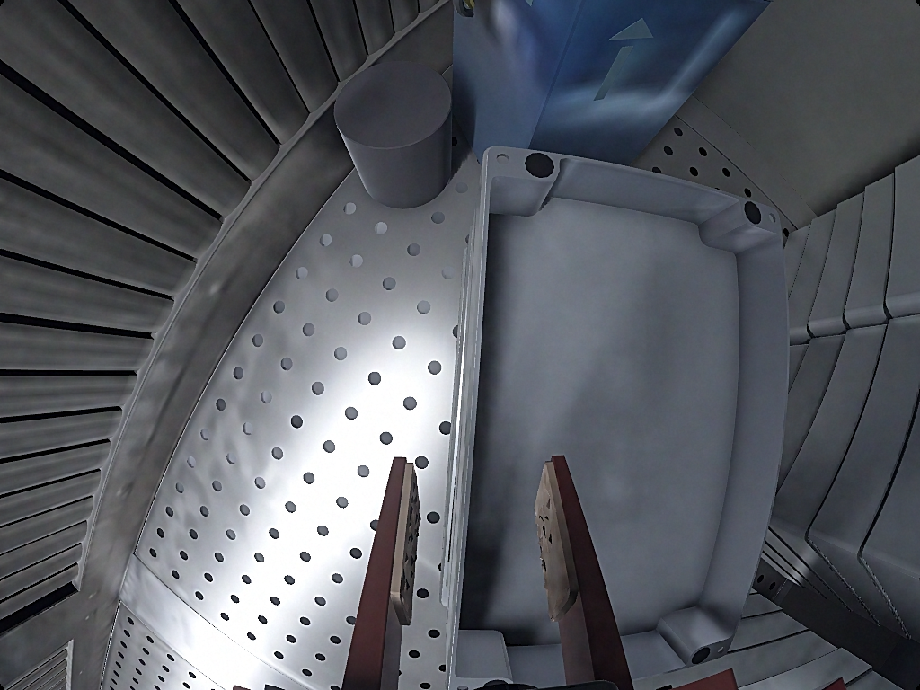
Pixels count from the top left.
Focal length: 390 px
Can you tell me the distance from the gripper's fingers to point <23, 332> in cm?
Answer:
22.3cm
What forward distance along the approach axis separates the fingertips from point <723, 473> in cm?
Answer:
4.6cm
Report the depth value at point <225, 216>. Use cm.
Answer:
22.4cm
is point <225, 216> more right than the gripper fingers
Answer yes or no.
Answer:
No
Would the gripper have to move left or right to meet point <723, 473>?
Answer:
Right
